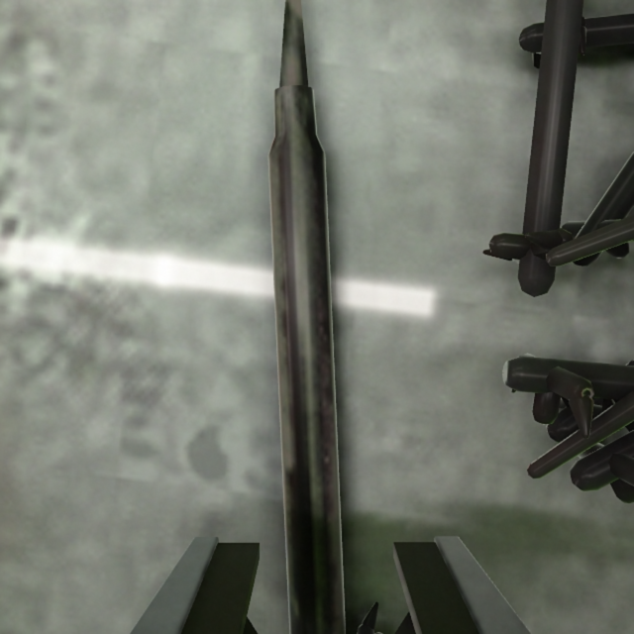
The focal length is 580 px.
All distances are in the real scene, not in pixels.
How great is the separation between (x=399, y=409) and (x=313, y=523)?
0.105 ft

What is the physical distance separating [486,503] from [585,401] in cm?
6.2

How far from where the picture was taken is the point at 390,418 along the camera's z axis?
135 mm

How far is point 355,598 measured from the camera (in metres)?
0.14

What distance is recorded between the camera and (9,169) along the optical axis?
13.3 centimetres

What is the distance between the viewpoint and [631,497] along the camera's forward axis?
0.10 metres

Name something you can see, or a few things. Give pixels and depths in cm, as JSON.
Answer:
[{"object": "scrap runner", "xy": [615, 233], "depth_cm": 7.9}]

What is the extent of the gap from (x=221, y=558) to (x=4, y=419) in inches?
2.72

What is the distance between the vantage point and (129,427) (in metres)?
0.13

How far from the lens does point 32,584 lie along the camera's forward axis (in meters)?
0.14

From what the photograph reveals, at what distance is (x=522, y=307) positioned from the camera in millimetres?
134

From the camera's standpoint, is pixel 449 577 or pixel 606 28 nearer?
pixel 449 577

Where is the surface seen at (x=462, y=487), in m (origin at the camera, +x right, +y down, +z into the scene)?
(0.034, 0.040, 0.135)

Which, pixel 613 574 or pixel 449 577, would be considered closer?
pixel 449 577

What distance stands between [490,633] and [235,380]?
77mm

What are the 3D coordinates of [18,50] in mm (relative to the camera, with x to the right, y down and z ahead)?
(-68, -61, 132)

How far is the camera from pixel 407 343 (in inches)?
5.29
